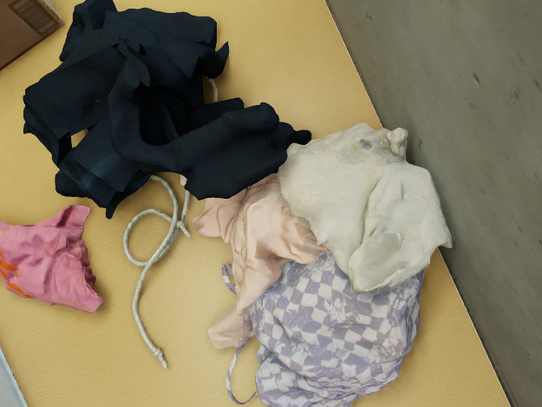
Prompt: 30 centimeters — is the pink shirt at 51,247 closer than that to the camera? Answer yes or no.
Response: no

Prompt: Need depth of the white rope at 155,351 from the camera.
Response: 54.9 centimeters

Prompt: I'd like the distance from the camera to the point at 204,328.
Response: 55.8 centimeters

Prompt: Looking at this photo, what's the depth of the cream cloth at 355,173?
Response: 47.9 centimeters

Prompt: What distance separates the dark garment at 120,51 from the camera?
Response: 47.6 centimeters

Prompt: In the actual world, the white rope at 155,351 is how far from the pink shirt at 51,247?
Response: 21.5 centimeters

